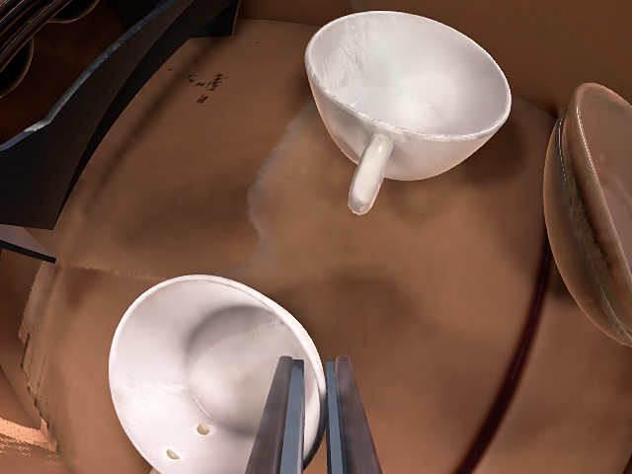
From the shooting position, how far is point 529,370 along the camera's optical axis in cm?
10.0

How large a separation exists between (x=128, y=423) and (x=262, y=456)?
0.060 m

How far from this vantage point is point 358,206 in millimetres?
88

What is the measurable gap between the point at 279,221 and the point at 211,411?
0.311 ft

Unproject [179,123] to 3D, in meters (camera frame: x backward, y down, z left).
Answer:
(-0.158, -0.076, 0.091)

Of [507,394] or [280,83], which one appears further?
[280,83]

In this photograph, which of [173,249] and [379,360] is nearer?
[379,360]

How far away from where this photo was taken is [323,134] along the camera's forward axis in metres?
0.147

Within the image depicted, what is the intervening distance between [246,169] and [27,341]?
221 mm

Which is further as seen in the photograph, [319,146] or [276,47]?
[276,47]

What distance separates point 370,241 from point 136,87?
162 millimetres

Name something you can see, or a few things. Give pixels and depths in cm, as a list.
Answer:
- white teacup (431,113): 14.2 cm
- brown bowl (565,228): 7.6 cm

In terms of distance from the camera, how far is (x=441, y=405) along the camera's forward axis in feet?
0.331

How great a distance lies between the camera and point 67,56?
0.459ft

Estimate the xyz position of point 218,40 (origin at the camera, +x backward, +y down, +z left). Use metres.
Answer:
(-0.188, -0.171, 0.085)

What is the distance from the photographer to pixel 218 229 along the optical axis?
13.3 cm

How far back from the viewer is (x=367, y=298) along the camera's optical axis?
4.67 inches

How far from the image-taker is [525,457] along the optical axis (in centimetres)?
8.4
